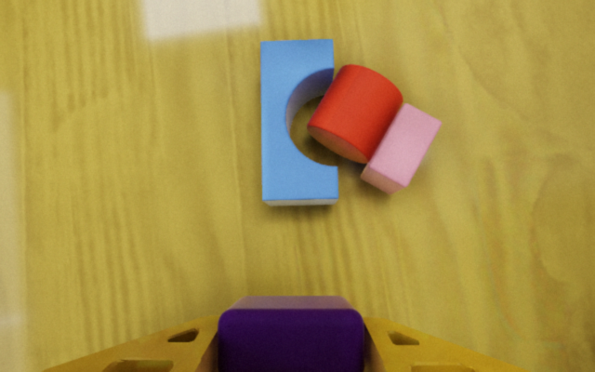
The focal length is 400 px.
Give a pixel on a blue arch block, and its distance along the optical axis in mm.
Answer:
(303, 78), 149 mm

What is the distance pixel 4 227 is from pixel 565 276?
0.240 meters

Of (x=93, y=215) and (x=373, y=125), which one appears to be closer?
(x=373, y=125)

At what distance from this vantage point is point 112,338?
16.8 centimetres

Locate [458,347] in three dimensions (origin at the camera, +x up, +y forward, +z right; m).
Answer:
(-0.030, 0.074, 0.030)

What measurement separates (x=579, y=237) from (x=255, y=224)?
13.6 cm

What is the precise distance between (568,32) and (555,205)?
0.255 ft

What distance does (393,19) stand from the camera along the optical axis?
18.1 cm

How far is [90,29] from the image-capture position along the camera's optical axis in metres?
0.185

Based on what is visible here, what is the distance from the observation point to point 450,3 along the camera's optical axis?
7.12 inches

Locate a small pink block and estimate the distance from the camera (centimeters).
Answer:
(406, 128), 14.5 centimeters

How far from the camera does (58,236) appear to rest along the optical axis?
174 millimetres

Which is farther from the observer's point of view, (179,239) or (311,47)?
(179,239)

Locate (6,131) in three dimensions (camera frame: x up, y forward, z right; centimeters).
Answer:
(2.5, 18.1, -13.1)

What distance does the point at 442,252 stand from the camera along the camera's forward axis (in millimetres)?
168

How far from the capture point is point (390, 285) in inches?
6.56

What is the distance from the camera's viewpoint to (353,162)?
17.4 centimetres

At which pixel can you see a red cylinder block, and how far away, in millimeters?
(359, 125), 146 millimeters

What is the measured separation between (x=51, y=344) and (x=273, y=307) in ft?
0.448
